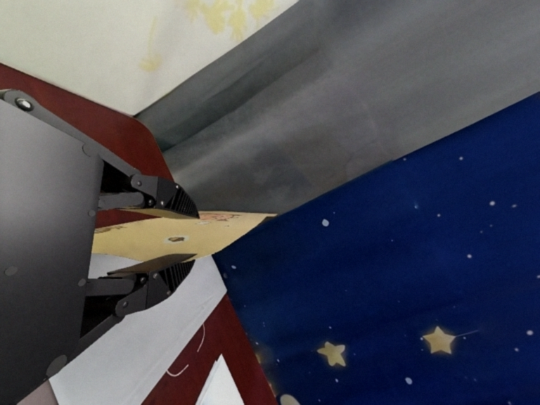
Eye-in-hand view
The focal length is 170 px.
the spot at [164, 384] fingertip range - 0.27 m.
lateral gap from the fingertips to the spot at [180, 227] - 0.07 m left.
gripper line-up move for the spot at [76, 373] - 0.13 m left; 0.15 m down.
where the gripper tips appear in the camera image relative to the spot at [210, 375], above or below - Above.
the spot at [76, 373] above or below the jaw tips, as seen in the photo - Below.
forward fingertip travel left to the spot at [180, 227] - 0.10 m.
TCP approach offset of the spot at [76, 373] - 0.03 m.
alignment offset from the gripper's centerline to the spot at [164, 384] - 0.09 m left; 0.23 m down.
